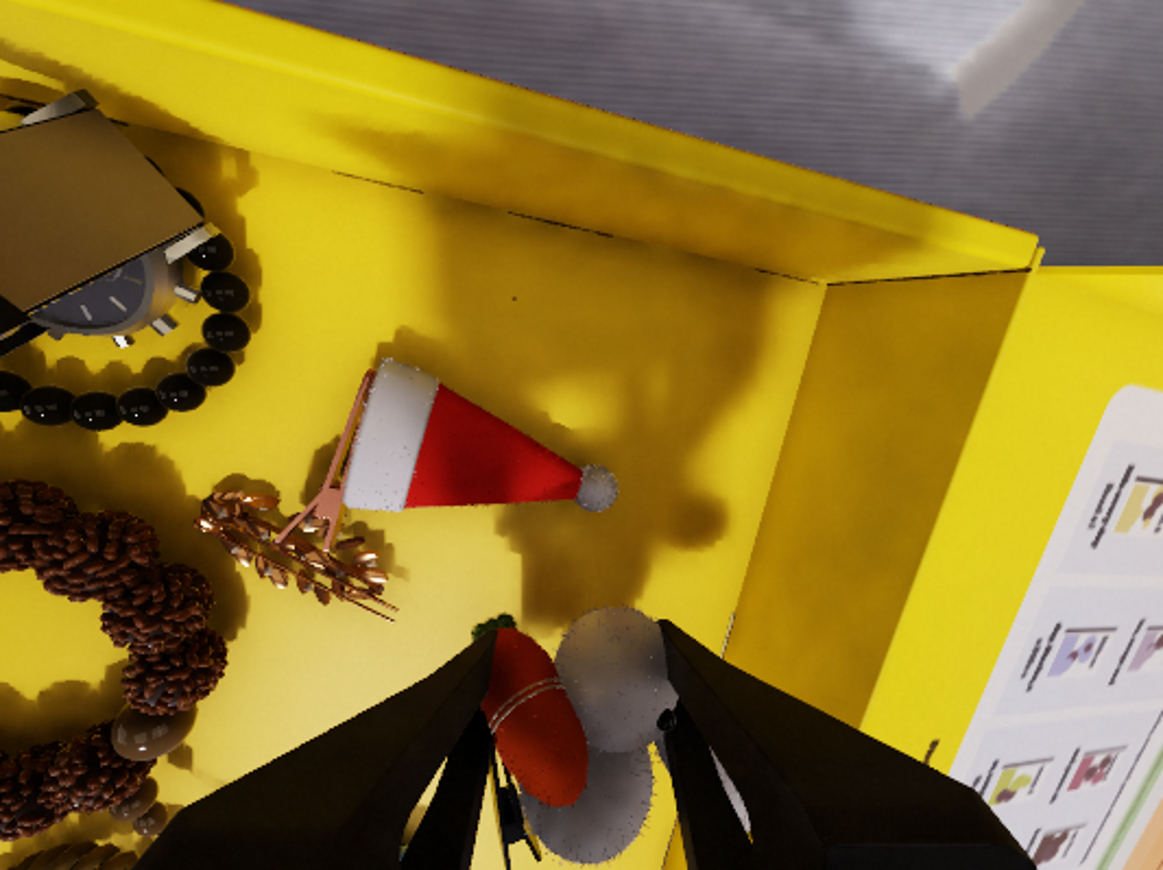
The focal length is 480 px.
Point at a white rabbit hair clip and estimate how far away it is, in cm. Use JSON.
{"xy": [535, 705], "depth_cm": 10.0}
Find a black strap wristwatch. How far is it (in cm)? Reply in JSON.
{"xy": [64, 221], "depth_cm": 7.6}
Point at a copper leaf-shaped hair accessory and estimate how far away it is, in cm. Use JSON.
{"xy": [302, 578], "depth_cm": 12.5}
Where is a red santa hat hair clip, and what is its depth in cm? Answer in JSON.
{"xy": [435, 461], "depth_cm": 11.6}
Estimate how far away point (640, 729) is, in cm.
10.1
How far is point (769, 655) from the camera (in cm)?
14.1
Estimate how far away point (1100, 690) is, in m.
0.132
